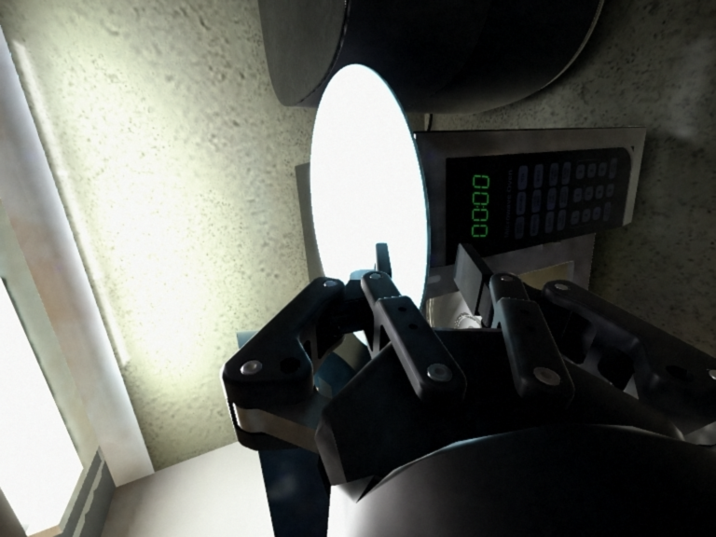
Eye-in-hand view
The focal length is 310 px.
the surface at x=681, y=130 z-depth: 28.8 cm
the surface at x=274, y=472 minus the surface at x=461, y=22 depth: -4.9 cm
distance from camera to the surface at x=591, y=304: 10.9 cm
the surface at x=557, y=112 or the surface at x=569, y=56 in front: the surface at x=569, y=56
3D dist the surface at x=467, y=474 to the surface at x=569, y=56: 43.9 cm
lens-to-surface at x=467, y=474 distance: 4.1 cm
